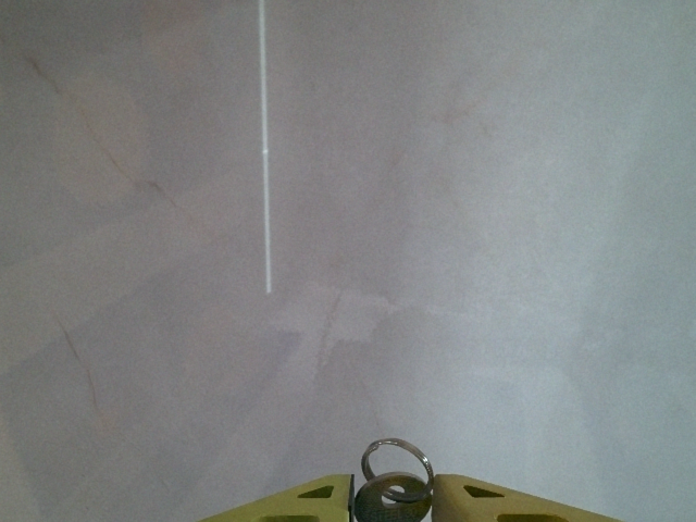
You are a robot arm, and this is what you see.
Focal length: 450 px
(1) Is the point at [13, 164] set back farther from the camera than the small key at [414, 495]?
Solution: yes
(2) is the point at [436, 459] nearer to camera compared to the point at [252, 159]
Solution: no
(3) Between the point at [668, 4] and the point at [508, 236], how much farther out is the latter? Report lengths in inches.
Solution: That's about 1.4 inches.
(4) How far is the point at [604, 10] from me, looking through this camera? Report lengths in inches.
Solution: Approximately 4.5 inches.
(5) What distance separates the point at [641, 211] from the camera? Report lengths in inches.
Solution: Approximately 5.1 inches.
